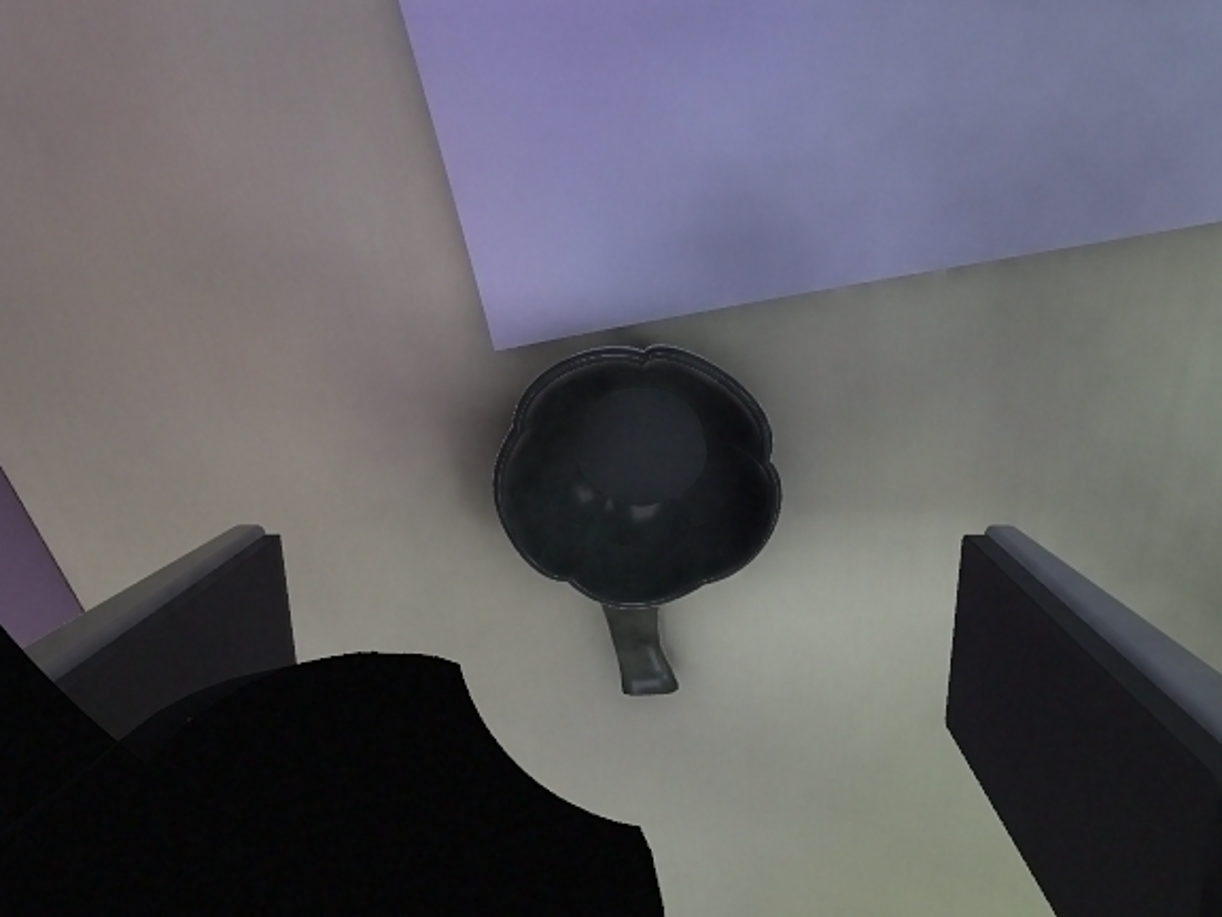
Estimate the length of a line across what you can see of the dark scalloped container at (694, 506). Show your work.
Actual span: about 6.4 cm
Edge pixels: (509, 431), (738, 570)
Span in pixels = sqrt((738 - 509)^2 + (570 - 431)^2) = 268 px
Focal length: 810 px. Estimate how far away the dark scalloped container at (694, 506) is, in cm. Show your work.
Distance = focal length * actual span / span in pixels = 810 * 6.4 / 268 = 19.3 cm
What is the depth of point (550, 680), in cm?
24.4
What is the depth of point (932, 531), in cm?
22.0
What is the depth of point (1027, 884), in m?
0.287
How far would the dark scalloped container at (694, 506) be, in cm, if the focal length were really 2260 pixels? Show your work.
Distance = focal length * actual span / span in pixels = 2260 * 6.4 / 268 = 54.0 cm
